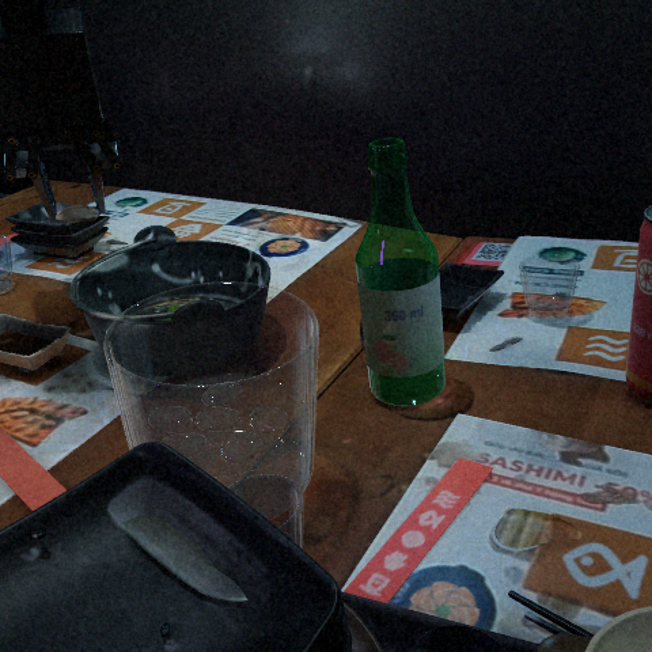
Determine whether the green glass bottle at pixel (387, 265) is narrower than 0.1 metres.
yep
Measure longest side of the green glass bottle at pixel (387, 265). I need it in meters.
about 0.209 metres
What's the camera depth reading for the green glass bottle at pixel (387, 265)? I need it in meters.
about 0.550 metres
